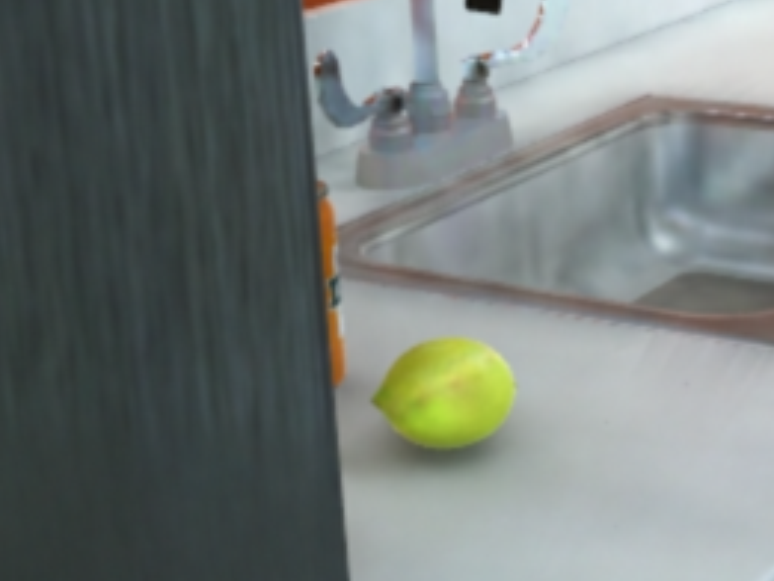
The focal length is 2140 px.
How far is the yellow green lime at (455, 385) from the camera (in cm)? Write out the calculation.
Real size: about 5.8 cm
Opposite edges: (403, 438), (491, 350)
Size in pixels = sqrt((491 - 403)^2 + (438 - 350)^2) = 124 px
Distance from the camera = focal length * real size / size in pixels = 2140 * 5.8 / 124 = 100.1 cm
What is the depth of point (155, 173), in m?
0.518
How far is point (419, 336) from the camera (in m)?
1.170
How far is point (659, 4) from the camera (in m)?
1.964
